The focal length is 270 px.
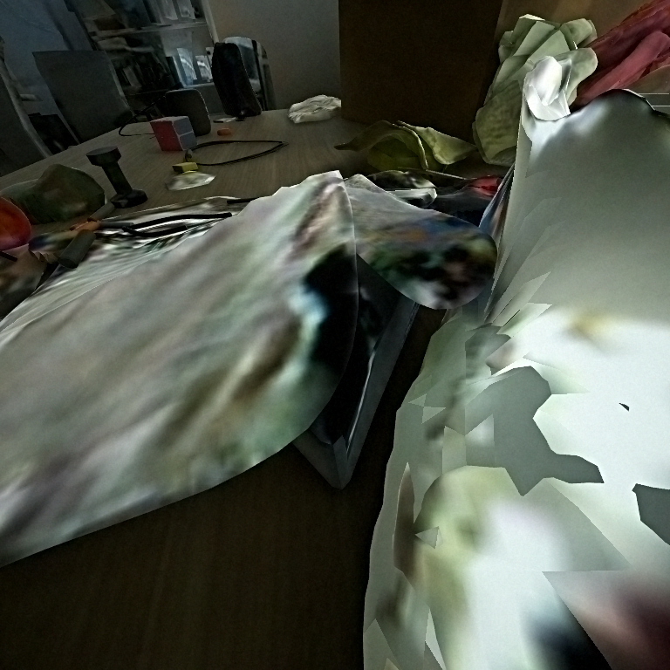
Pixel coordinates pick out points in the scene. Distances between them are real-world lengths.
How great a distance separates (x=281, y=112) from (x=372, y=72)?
45.3 cm

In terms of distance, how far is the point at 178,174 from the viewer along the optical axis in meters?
0.460

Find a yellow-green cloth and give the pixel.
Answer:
(451, 154)

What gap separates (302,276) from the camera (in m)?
0.124

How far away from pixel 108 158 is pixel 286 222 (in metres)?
0.322

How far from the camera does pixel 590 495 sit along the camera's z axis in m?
0.045

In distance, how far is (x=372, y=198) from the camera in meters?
0.209

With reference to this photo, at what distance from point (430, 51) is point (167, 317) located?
24.10 inches

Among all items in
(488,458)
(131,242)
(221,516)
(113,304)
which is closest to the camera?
(488,458)

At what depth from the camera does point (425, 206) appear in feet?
0.795

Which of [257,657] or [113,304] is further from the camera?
[113,304]

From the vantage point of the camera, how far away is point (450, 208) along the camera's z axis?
0.246m

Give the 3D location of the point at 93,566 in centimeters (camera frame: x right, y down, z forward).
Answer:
(-8.8, 8.4, 9.9)

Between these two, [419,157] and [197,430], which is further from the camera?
[419,157]

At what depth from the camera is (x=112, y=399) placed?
0.102 m

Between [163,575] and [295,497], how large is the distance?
0.165 feet

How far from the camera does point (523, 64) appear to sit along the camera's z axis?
317 millimetres

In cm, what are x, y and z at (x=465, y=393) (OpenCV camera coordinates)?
(3.7, 1.6, 7.7)

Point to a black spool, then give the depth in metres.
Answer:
(138,197), 0.360 metres
